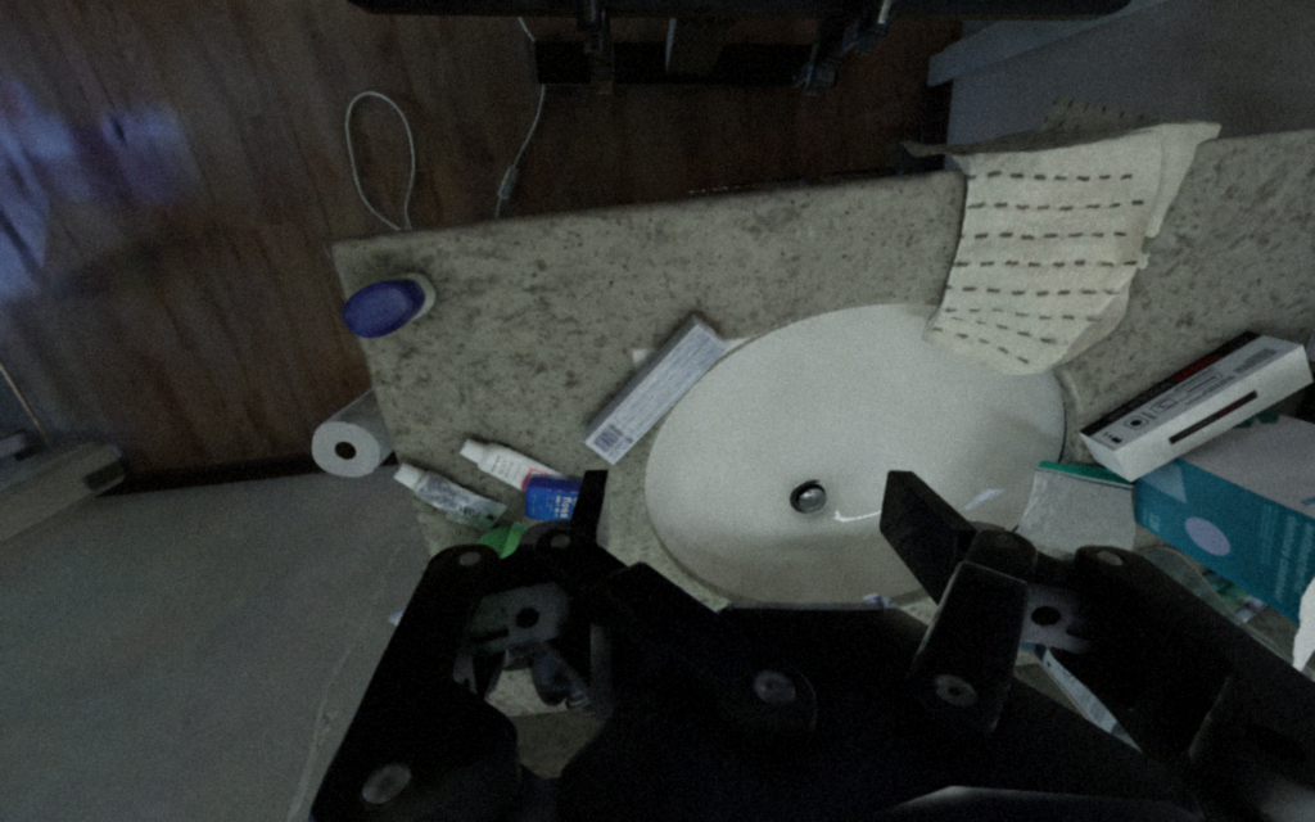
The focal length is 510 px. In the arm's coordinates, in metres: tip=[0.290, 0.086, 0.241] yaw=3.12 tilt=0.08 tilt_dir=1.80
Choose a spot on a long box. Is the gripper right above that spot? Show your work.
Long box: at (609, 429)
Where the gripper would land: (680, 308)
Error right in the image ≈ -0.060 m
Error up in the image ≈ -0.099 m
Image right, in the arm's axes = (cos(yaw), sin(yaw)) = (cos(3.12), sin(3.12)) = (-1.000, 0.022)
Image up, in the arm's axes = (-sin(yaw), cos(yaw)) = (-0.022, -1.000)
Move = error right × image right + error up × image up = -0.060 × (-1.000, 0.022) + (-0.099) × (-0.022, -1.000) = (0.062, 0.098) m
Target = tip + move = (0.290, 0.086) + (0.062, 0.098) = (0.352, 0.184) m
Distance to move = √(0.062² + 0.098²) = 0.116 m
Lined up (within 0.02 m)? 0.116 ≥ 0.02, so no
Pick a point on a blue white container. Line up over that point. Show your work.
Blue white container: at (373, 305)
Where the gripper would land: (680, 308)
Error right in the image ≈ -0.225 m
Error up in the image ≈ 0.011 m
Image right, in the arm's axes = (cos(yaw), sin(yaw)) = (cos(3.12), sin(3.12)) = (-1.000, 0.022)
Image up, in the arm's axes = (-sin(yaw), cos(yaw)) = (-0.022, -1.000)
Move = error right × image right + error up × image up = -0.225 × (-1.000, 0.022) + 0.011 × (-0.022, -1.000) = (0.225, -0.016) m
Target = tip + move = (0.290, 0.086) + (0.225, -0.016) = (0.515, 0.070) m
Distance to move = √(0.225² + (-0.016)²) = 0.226 m
Lined up to begin with (within 0.02 m)? 0.226 ≥ 0.02, so no
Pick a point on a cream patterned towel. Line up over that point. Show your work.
Cream patterned towel: at (1078, 172)
Where the gripper would land: (680, 308)
Error right in the image ≈ 0.302 m
Error up in the image ≈ 0.108 m
Image right, in the arm's axes = (cos(yaw), sin(yaw)) = (cos(3.12), sin(3.12)) = (-1.000, 0.022)
Image up, in the arm's axes = (-sin(yaw), cos(yaw)) = (-0.022, -1.000)
Move = error right × image right + error up × image up = 0.302 × (-1.000, 0.022) + 0.108 × (-0.022, -1.000) = (-0.304, -0.101) m
Target = tip + move = (0.290, 0.086) + (-0.304, -0.101) = (-0.014, -0.015) m
Distance to move = √((-0.304)² + (-0.101)²) = 0.320 m
Lined up to begin with (within 0.02 m)? 0.320 ≥ 0.02, so no
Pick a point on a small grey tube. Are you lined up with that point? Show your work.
Small grey tube: at (480, 516)
Where the gripper would land: (680, 308)
Error right in the image ≈ -0.188 m
Error up in the image ≈ -0.203 m
Image right, in the arm's axes = (cos(yaw), sin(yaw)) = (cos(3.12), sin(3.12)) = (-1.000, 0.022)
Image up, in the arm's axes = (-sin(yaw), cos(yaw)) = (-0.022, -1.000)
Move = error right × image right + error up × image up = -0.188 × (-1.000, 0.022) + (-0.203) × (-0.022, -1.000) = (0.192, 0.199) m
Target = tip + move = (0.290, 0.086) + (0.192, 0.199) = (0.482, 0.285) m
Distance to move = √(0.192² + 0.199²) = 0.277 m
Lined up (within 0.02 m)? 0.277 ≥ 0.02, so no
